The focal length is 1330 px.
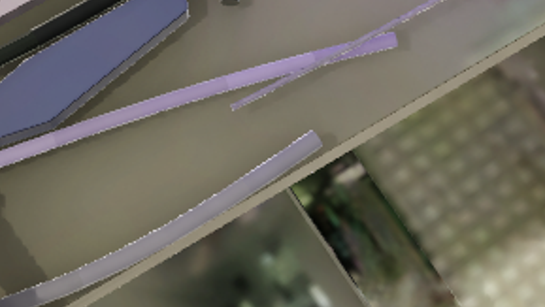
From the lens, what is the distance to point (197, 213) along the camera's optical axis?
2.123 ft

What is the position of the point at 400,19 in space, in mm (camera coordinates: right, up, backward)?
(65, 68, -680)

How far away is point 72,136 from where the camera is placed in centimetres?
66.3

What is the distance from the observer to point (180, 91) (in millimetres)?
672

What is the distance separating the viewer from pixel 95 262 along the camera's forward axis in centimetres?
64.0

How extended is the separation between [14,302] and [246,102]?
0.15 m

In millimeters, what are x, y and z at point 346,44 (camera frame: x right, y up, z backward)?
(37, 56, -683)

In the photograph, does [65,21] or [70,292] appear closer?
[70,292]

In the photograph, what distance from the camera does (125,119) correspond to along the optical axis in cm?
66.7

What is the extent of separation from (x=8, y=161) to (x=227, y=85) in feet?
0.38

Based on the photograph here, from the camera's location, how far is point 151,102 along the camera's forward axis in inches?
26.34

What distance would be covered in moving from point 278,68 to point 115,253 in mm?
125

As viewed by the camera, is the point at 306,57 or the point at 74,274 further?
the point at 306,57

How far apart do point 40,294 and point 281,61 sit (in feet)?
0.55

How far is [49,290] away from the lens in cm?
63.4

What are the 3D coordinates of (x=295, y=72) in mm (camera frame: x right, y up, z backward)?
(11, 41, -672)

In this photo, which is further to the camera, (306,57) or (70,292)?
(306,57)

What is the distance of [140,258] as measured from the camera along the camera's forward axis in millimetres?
643

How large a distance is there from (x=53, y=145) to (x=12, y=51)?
5.5 centimetres

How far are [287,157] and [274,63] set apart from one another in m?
0.05

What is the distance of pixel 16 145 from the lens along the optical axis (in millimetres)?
661
